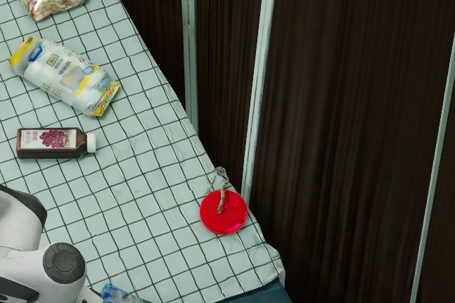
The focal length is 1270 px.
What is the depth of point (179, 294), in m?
2.394
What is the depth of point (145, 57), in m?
2.642
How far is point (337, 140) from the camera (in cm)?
206.0
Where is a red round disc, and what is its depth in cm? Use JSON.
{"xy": [219, 211], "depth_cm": 245.3}
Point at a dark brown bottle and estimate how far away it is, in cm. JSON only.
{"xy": [70, 144], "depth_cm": 250.5}
